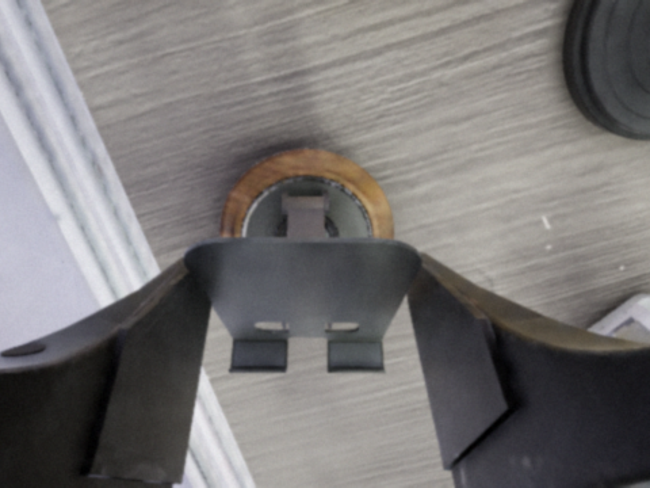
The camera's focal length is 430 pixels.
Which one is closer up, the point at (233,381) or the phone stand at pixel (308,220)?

That's the phone stand at pixel (308,220).

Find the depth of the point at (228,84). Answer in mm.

Looks like 231 millimeters.

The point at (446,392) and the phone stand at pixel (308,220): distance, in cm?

~10.9 centimeters

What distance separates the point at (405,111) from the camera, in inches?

I'd say 9.6 inches.

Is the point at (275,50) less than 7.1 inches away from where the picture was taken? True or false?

False

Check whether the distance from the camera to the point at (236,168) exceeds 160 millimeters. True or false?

True

